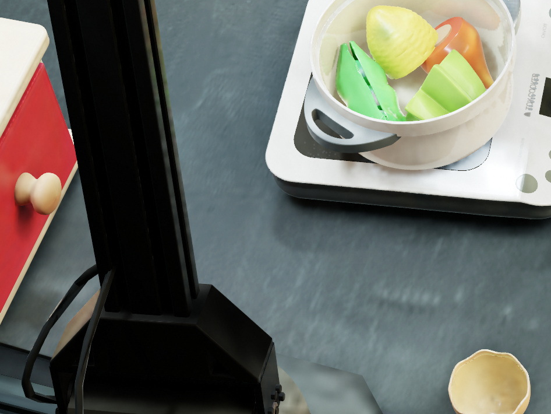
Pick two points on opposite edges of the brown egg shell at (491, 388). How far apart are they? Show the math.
Actual span ≈ 4.3 cm
Endpoints: (448, 388), (530, 388)
Span in pixels = 530 - 448 = 82 px
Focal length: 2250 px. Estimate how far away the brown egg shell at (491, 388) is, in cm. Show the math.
Distance from the camera = focal length * actual span / span in pixels = 2250 * 4.3 / 82 = 118.0 cm
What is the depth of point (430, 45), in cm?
128.6
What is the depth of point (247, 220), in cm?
130.3
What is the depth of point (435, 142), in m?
1.237
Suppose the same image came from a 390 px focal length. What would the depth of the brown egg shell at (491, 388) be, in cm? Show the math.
Distance from the camera = focal length * actual span / span in pixels = 390 * 4.3 / 82 = 20.5 cm
